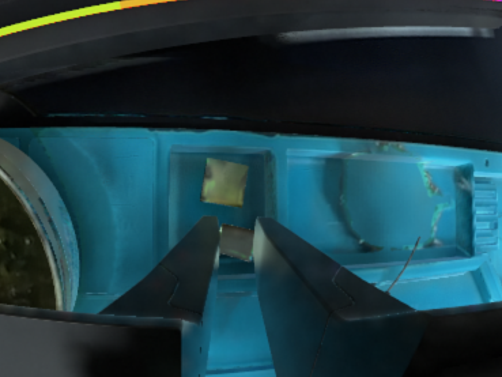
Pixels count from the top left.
check: width of the small gold square component at pixel [233, 181] < 30 mm? Answer: yes
How far from the camera would you say the small gold square component at pixel [233, 181] is? Answer in mm. Answer: roughly 132 mm
